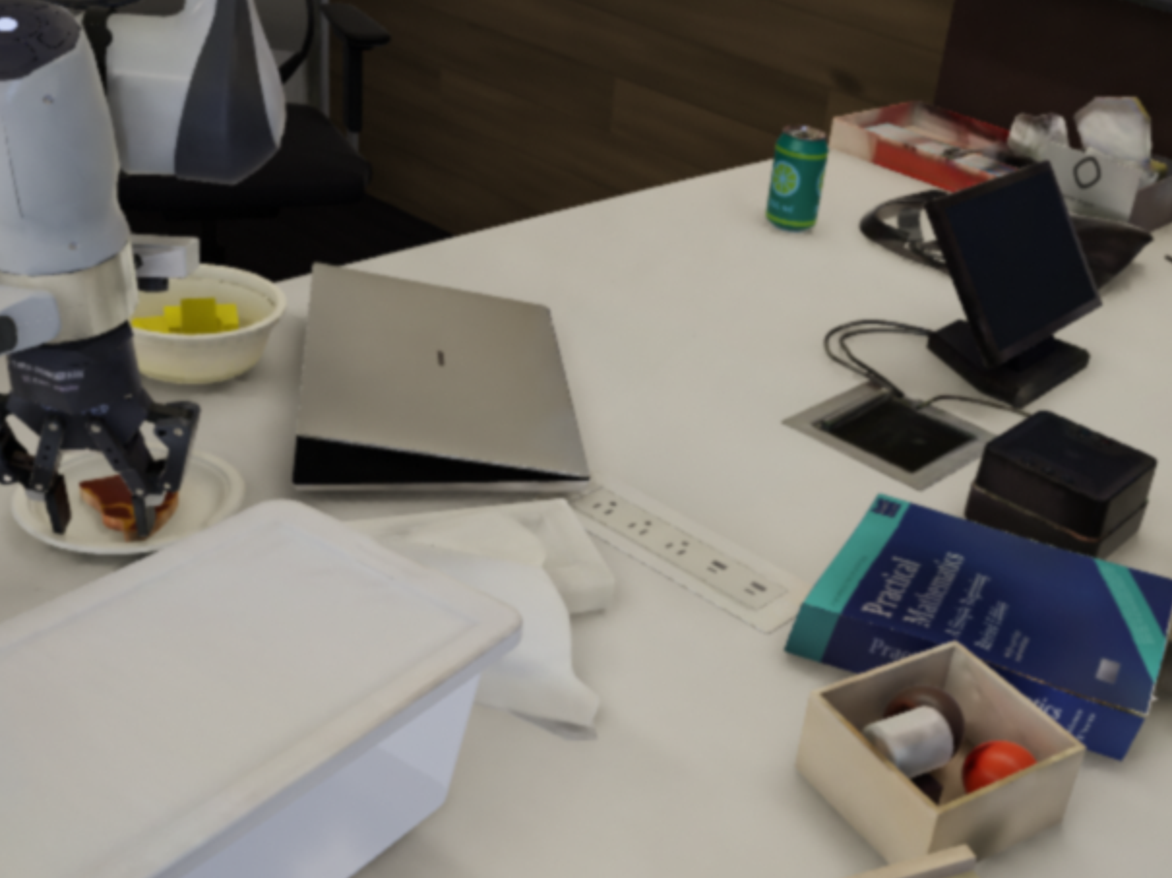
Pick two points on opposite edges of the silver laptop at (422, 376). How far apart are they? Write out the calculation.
Real span ≈ 23.4 cm
Opposite edges: (302, 376), (565, 378)
Span in the image = sqrt((565 - 302)^2 + (378 - 376)^2) = 263 px
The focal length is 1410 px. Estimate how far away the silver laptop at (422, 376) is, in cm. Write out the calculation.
Depth = focal length * real span / span in the image = 1410 * 23.4 / 263 = 125.5 cm
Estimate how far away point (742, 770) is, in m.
0.887
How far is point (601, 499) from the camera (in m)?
1.143
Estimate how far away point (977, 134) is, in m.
2.252
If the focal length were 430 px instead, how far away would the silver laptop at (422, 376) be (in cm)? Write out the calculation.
Depth = focal length * real span / span in the image = 430 * 23.4 / 263 = 38.3 cm
